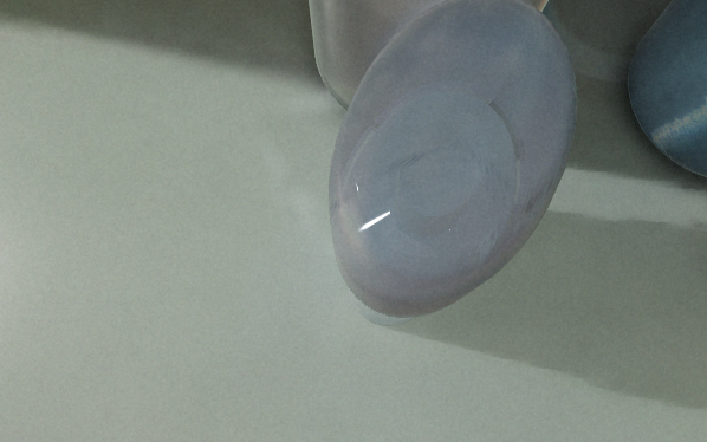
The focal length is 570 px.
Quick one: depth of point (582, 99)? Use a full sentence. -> Judging by eye, point (582, 99) is 220 millimetres from the camera.
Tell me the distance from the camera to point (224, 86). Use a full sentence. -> The distance from the camera to point (224, 86) is 220 millimetres.
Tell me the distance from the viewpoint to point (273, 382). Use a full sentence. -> The camera sees point (273, 382) at a depth of 192 millimetres.
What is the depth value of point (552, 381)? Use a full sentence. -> The camera is separated from point (552, 381) by 192 millimetres.
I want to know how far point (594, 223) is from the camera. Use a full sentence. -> Relative to the camera, point (594, 223) sits at a depth of 207 millimetres.
